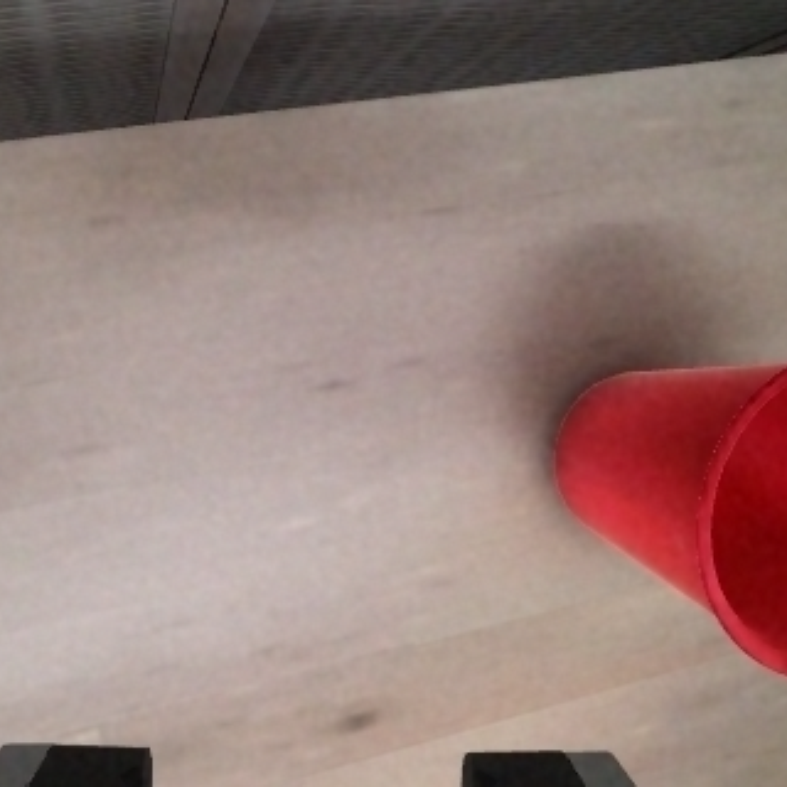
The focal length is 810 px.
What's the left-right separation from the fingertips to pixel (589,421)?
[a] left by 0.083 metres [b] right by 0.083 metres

[b]

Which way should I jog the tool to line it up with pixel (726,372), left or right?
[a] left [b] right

[b]

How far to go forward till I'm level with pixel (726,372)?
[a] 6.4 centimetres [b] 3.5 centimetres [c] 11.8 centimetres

[c]

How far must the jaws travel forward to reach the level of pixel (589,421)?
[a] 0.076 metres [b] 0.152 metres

[b]

